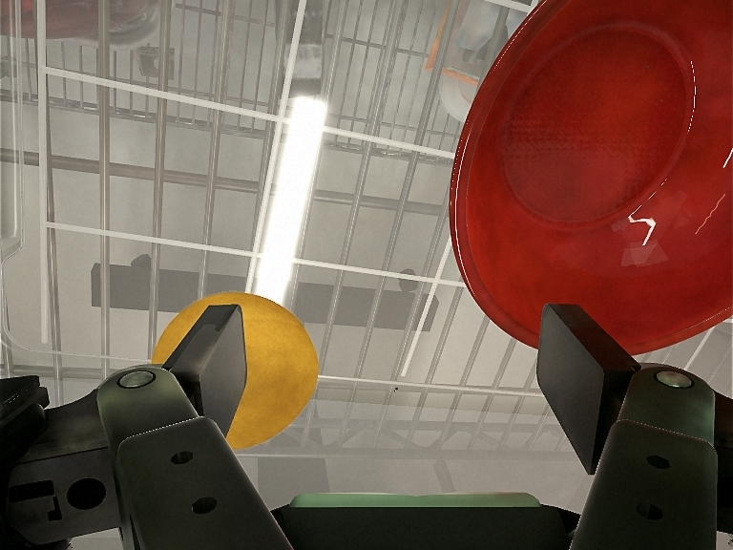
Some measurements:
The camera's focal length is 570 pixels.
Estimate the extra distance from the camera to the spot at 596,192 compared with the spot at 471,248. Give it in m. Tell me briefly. 0.055 meters.
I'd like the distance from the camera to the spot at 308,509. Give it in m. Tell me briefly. 0.066 meters or so.
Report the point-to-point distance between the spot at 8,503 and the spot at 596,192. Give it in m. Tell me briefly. roughly 0.241 meters
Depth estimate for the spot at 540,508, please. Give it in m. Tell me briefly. Close to 0.066 meters.
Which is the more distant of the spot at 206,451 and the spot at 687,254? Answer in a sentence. The spot at 687,254 is further.
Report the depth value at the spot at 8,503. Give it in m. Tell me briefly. 0.082 meters, roughly.
